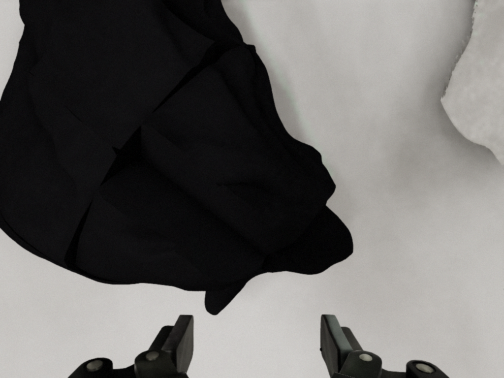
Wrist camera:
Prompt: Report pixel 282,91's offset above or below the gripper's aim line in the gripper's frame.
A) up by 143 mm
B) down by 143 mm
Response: A) up by 143 mm

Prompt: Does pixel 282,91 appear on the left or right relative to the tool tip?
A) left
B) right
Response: B) right

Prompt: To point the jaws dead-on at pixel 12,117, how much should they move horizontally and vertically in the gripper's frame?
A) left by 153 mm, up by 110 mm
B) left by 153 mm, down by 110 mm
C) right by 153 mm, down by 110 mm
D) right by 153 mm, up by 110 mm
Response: A) left by 153 mm, up by 110 mm

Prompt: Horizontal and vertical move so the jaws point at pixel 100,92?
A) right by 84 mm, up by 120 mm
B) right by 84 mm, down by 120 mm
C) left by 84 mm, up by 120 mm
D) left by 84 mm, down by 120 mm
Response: C) left by 84 mm, up by 120 mm

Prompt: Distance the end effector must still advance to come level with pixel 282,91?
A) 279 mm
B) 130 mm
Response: B) 130 mm

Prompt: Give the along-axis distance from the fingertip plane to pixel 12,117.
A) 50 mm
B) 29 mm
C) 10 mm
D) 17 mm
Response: A) 50 mm

